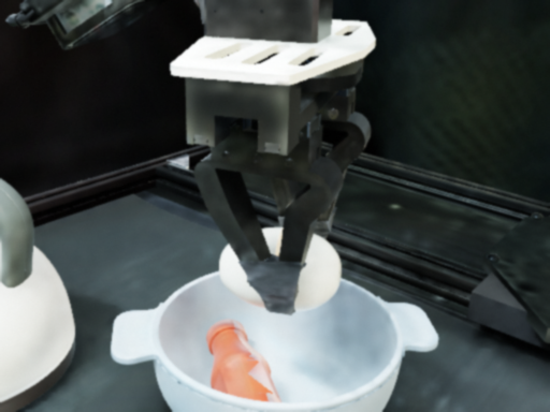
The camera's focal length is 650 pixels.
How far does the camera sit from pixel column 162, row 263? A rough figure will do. Roughly 0.48 m.
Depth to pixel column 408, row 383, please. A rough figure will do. Roughly 0.36 m.
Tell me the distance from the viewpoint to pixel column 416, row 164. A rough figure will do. Roughly 0.70 m.
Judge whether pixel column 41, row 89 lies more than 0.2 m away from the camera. Yes.
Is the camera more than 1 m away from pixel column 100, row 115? No.
